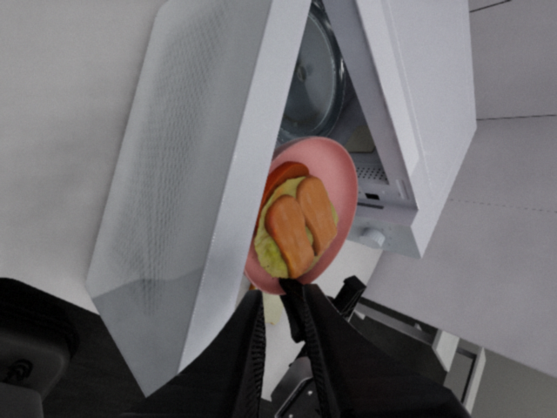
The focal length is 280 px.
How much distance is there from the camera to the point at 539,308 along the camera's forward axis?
0.652 m

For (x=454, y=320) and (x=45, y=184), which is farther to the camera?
(x=454, y=320)

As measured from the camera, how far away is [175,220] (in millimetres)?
208

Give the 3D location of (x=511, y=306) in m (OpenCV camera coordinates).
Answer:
(0.568, 0.239, 0.680)

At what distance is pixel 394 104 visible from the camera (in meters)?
0.302

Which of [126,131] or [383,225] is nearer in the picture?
[126,131]

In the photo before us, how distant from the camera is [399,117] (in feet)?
1.035

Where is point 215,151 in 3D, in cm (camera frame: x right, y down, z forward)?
(-4.2, -3.9, 18.7)

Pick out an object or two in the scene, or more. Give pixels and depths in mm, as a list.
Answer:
- lettuce (274, 260): 348 mm
- orange-brown meat (282, 214): 319 mm

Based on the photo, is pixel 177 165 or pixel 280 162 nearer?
pixel 177 165

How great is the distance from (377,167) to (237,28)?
30.5 cm

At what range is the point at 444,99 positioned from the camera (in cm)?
39.9

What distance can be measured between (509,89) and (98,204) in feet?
4.159

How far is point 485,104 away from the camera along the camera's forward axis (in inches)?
41.26

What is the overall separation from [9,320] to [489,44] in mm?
1602

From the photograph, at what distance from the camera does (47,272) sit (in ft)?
1.055

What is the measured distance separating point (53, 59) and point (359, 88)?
0.328 metres

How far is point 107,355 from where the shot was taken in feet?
3.582
